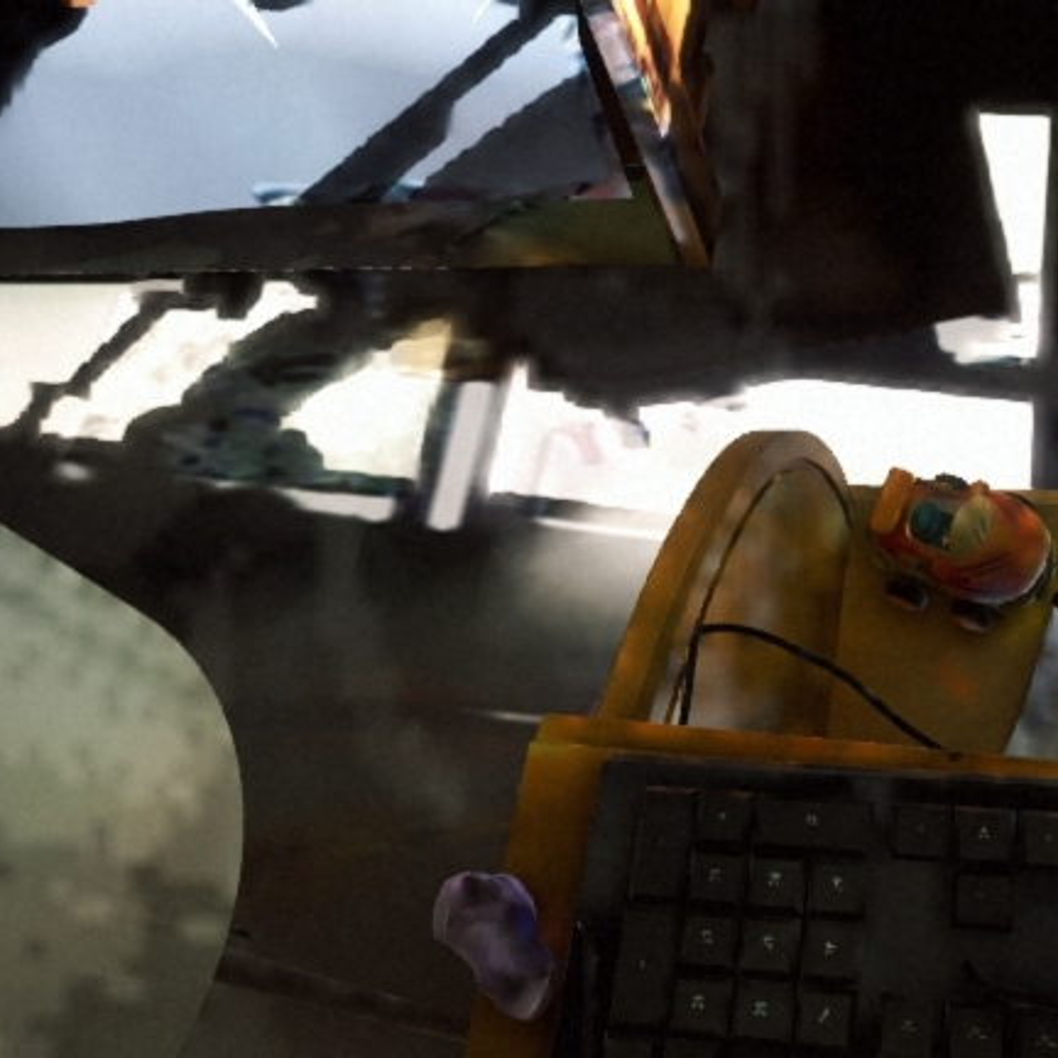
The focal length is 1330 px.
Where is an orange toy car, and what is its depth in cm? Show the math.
Position in the image: (966, 527)
Endpoints: (869, 519), (1052, 580)
Size in pixels = √((1052 − 869)² + (580 − 519)²) = 193 px
Actual size ≈ 12.7 cm
Distance from the camera = focal length × actual size / size in pixels = 1330 × 12.7 / 193 = 87.5 cm
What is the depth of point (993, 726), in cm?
86.2
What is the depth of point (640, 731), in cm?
46.2
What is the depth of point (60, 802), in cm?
48.4
